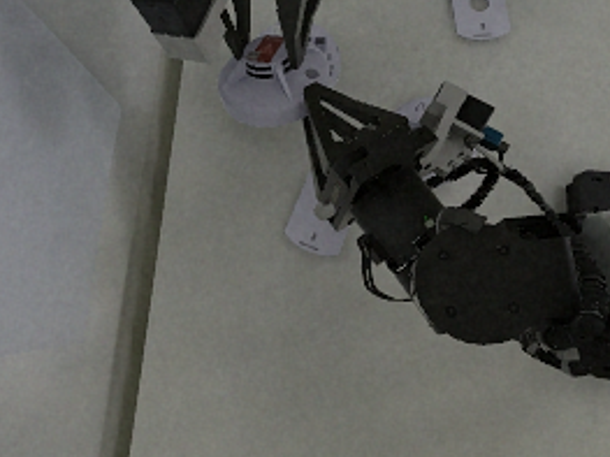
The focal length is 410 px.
Of pixel <286, 388> and pixel <321, 73>, the one sitting further away is pixel <286, 388>.
Comparing how far pixel <597, 418> and pixel <288, 35> are from the camera, the nearer is pixel <288, 35>.
From the lens, pixel <335, 256> is about 435 mm away.
